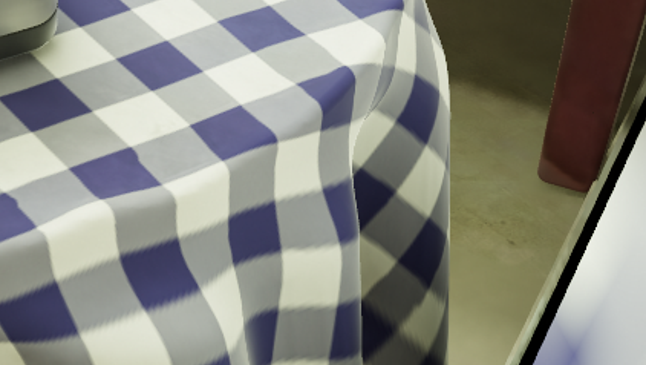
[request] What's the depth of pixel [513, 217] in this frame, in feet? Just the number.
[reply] 7.9
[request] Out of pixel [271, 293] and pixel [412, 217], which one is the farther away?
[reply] pixel [412, 217]
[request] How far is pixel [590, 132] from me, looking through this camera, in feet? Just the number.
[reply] 7.8
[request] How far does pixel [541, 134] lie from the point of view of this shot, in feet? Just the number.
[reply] 8.3
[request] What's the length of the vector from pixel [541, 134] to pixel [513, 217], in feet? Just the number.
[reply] 0.6
